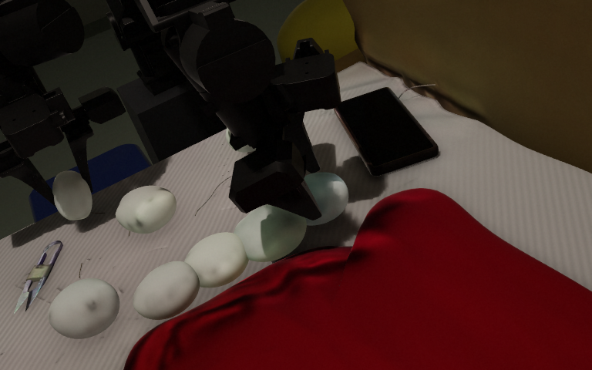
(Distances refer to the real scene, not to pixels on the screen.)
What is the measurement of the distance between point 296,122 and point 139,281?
0.222m

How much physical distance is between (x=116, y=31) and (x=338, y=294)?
606mm

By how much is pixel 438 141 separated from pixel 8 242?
0.516 metres

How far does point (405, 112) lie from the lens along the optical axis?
68.9cm

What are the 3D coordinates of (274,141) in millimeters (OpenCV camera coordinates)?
(-18, -36, 489)

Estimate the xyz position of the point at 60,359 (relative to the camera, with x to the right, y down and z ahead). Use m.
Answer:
(-0.210, 0.156, 0.527)

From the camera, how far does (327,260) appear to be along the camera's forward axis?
49.9 centimetres

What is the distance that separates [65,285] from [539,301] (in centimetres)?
45.3

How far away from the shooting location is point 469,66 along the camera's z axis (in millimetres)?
644

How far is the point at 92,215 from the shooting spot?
27.80 inches

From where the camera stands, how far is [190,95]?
937 mm

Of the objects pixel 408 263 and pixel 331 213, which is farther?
pixel 331 213

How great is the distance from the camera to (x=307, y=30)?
1860mm

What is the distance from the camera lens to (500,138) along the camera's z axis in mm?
622

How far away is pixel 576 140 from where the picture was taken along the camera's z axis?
1.818 ft

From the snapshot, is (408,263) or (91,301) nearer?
(408,263)

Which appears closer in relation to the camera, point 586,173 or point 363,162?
point 586,173
